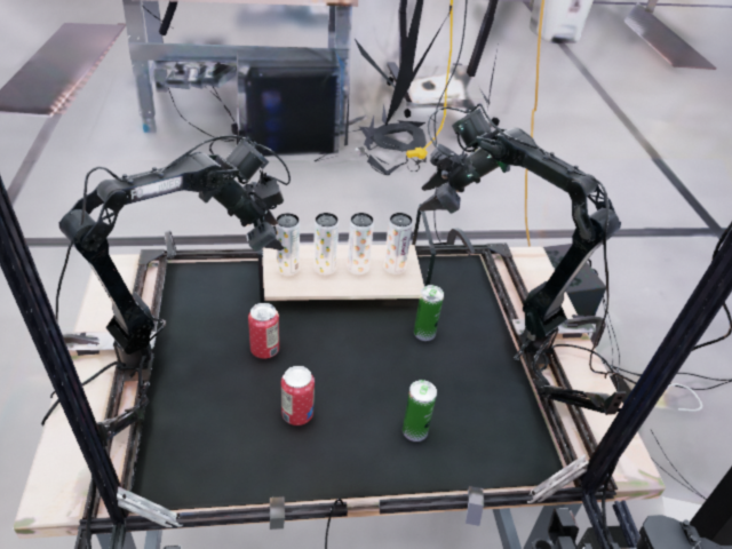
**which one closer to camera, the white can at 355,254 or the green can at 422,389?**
The green can

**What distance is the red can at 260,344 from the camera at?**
143cm

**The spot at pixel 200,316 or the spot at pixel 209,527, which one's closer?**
The spot at pixel 200,316

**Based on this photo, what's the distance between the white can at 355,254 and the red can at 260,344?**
33cm

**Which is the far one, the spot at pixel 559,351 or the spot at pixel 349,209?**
The spot at pixel 349,209

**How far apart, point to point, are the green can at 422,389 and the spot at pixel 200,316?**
59cm

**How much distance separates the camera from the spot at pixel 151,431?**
130cm

